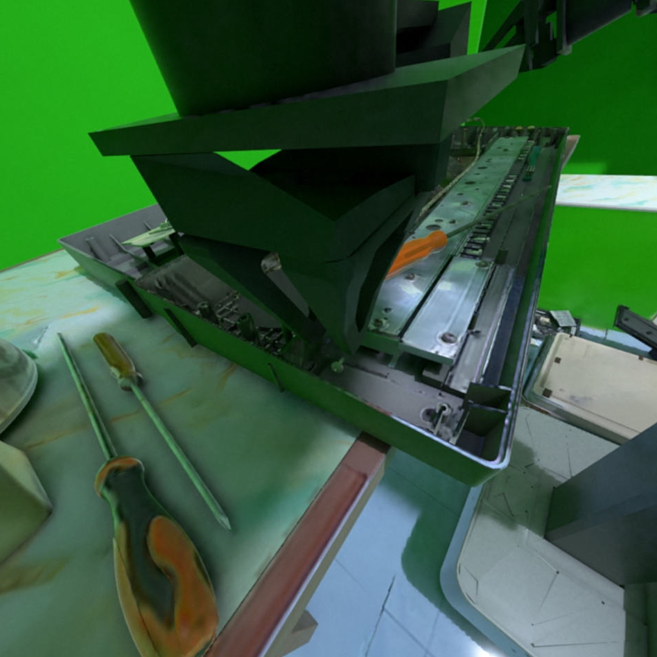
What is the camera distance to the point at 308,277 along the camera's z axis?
2.61 inches

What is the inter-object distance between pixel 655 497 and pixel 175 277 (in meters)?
0.603

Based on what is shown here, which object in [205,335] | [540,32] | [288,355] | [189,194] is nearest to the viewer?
[189,194]

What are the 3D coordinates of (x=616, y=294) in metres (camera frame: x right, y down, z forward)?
(1.258, -0.145, 1.107)

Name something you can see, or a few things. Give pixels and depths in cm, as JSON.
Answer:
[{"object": "orange handled screwdriver", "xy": [416, 248], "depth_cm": 18.9}]

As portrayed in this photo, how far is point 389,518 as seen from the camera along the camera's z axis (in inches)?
30.03

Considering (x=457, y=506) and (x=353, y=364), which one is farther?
(x=457, y=506)

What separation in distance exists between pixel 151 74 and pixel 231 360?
2.646ft

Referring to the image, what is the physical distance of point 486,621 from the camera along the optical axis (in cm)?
44.5

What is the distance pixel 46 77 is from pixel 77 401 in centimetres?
70.1

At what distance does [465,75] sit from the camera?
3.4 cm

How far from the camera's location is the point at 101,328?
0.799ft

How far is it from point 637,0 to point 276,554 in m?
0.604

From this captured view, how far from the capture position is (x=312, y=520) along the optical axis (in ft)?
0.350

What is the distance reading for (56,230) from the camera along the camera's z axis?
1.855 feet

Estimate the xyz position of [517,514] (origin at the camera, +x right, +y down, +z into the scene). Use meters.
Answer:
(0.416, 0.412, 0.538)

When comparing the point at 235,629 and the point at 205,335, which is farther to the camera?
the point at 205,335

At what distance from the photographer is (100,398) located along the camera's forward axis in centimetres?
17.7
